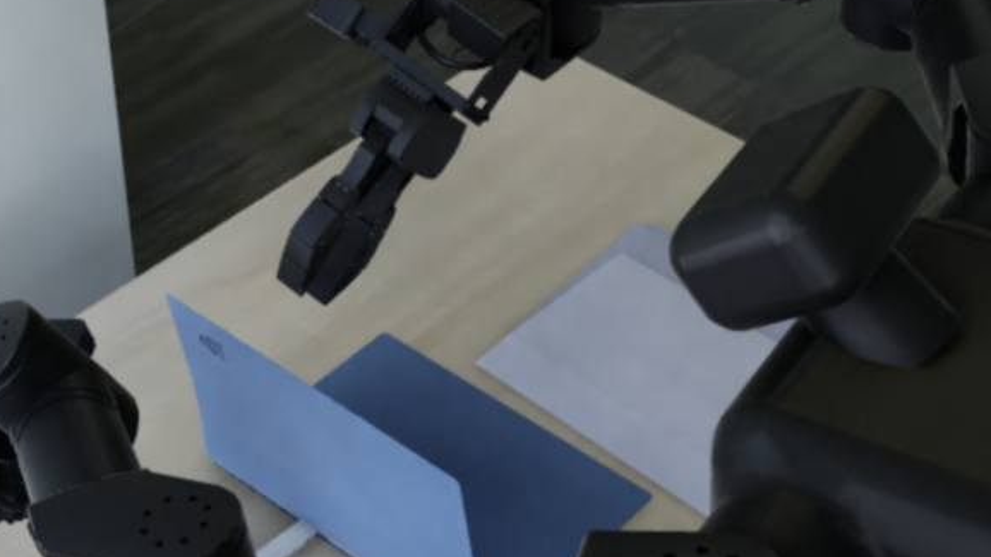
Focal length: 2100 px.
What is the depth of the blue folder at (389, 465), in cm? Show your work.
True size ≈ 37.9 cm
Edges: (202, 432), (639, 510)
Apparent size = √((639 − 202)² + (510 − 432)²) = 444 px
Depth = focal length × true size ÷ apparent size = 2100 × 37.9 ÷ 444 = 179.3 cm
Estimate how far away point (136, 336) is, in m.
1.99
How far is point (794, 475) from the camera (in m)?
1.15
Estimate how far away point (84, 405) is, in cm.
138.8
